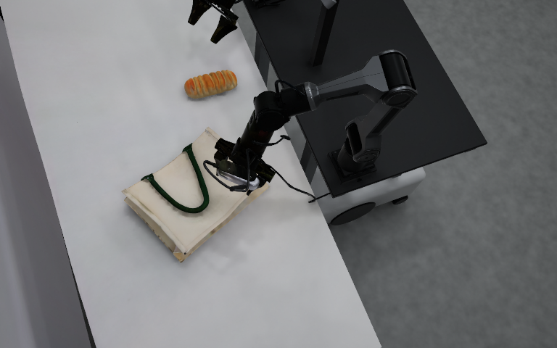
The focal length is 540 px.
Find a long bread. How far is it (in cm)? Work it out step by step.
Position in the image: (220, 85)
Endpoints: (185, 90), (236, 78)
Apparent size = √((236 − 185)² + (90 − 78)²) = 52 px
Physical size ≈ 15.3 cm
Depth = focal length × physical size / apparent size = 540 × 15.3 / 52 = 158.9 cm
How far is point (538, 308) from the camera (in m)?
2.198
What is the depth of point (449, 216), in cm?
232.7
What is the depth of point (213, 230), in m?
1.437
